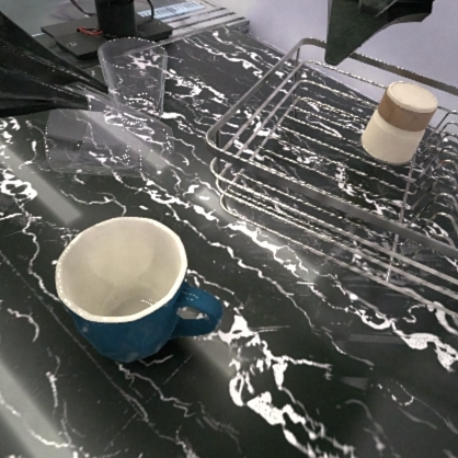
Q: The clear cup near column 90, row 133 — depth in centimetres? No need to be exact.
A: 23cm
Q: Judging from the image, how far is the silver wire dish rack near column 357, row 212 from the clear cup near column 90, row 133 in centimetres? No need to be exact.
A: 21cm
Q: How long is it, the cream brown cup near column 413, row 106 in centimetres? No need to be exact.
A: 11cm
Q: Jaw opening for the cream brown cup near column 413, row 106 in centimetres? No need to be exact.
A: 7cm
